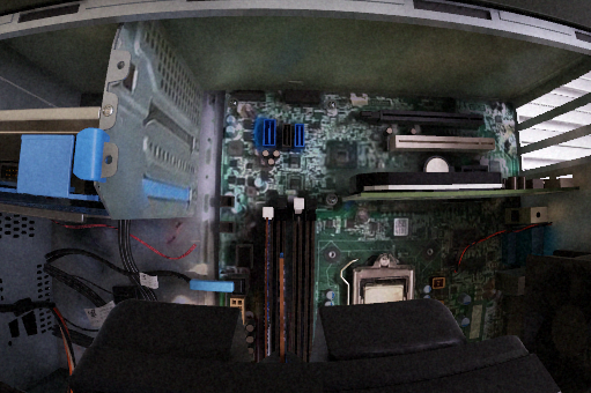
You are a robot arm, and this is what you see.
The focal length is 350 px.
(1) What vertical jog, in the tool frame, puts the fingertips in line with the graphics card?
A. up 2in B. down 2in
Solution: A
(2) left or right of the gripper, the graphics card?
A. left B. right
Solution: B
